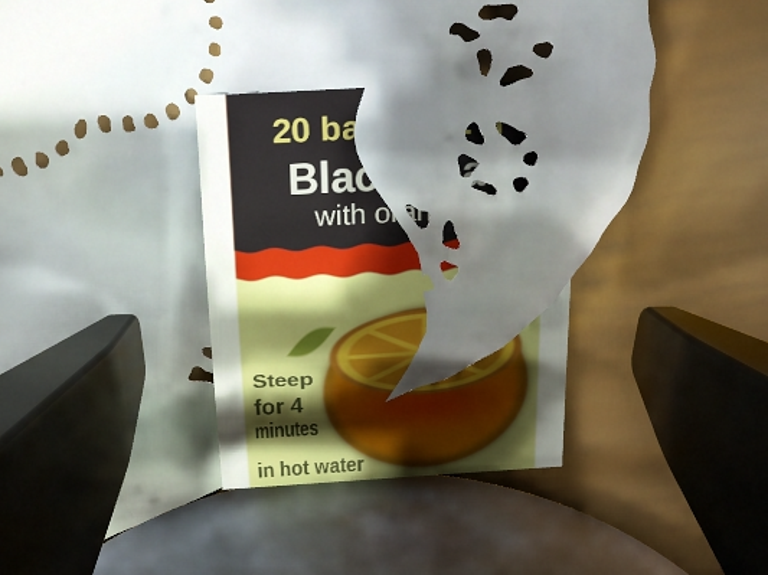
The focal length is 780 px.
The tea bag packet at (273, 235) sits 2.4 cm from the gripper's fingertips.
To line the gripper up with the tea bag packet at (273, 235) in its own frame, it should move 1.7 cm to the left and 1.3 cm up.
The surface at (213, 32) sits 5.2 cm from the gripper's fingertips.
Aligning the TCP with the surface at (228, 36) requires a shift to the left.
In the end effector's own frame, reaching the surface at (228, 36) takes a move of 2.3 cm to the left, 4.1 cm up and 1.9 cm forward.
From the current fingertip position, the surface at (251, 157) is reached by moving 2.0 cm to the left, 2.4 cm up and 1.3 cm forward.
